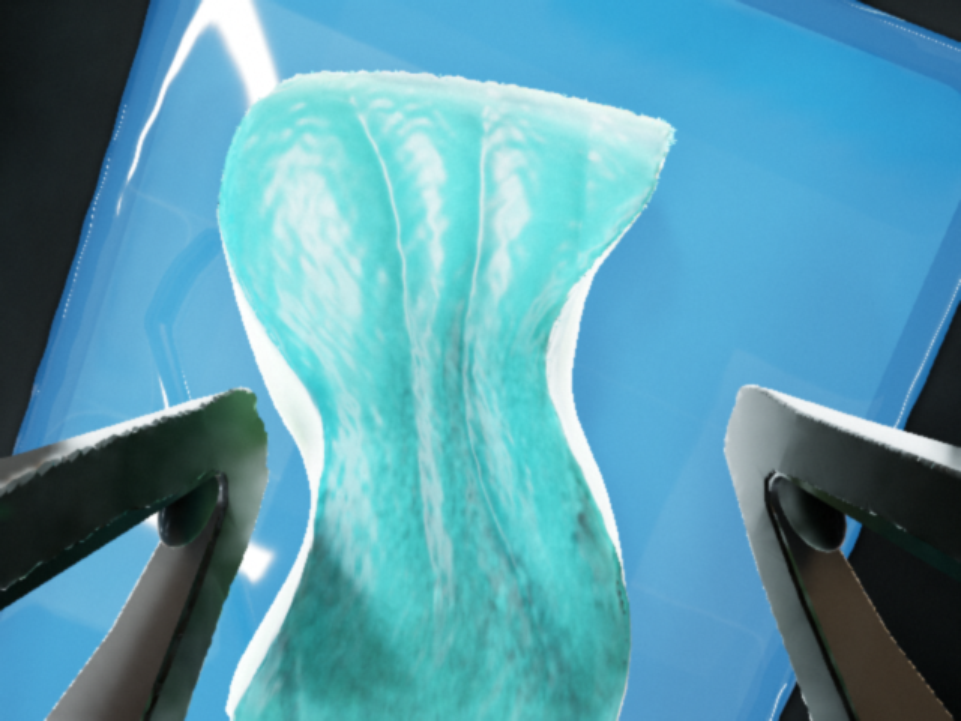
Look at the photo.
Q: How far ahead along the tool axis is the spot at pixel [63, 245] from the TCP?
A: 2.4 cm
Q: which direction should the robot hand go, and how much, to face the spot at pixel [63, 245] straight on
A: left: 8.2 cm / up: 2.4 cm
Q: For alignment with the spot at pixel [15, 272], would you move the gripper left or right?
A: left
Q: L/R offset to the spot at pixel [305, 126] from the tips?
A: left: 3.0 cm
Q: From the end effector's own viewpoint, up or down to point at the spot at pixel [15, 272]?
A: up
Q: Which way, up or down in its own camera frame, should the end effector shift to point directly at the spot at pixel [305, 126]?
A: up
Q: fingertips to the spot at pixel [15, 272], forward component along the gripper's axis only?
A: 1.6 cm
